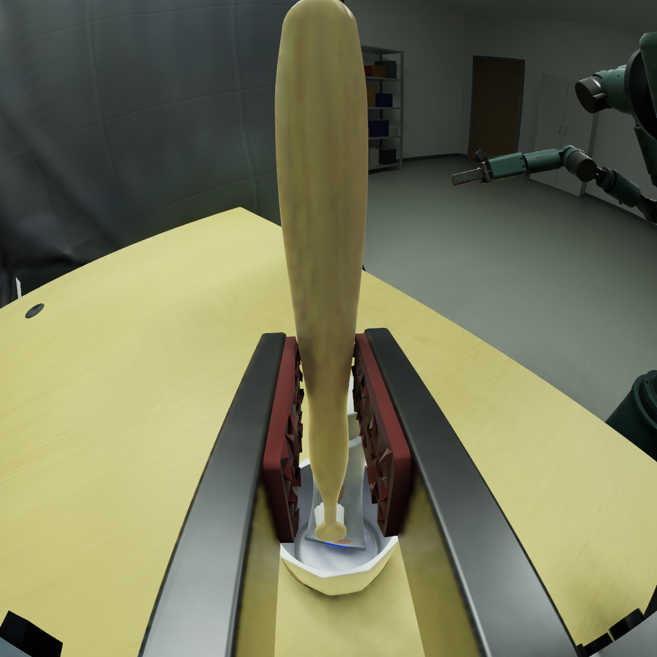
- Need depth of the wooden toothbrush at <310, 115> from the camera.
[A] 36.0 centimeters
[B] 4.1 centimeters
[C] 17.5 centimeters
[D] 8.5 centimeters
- B
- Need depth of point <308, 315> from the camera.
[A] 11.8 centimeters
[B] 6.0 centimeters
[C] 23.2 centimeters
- B
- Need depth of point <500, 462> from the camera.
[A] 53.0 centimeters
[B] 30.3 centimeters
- B
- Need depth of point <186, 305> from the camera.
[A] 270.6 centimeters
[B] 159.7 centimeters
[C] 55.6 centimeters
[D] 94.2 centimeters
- C
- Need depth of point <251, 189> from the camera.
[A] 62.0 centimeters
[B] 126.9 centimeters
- B
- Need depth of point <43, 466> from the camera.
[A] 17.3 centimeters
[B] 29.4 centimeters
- B
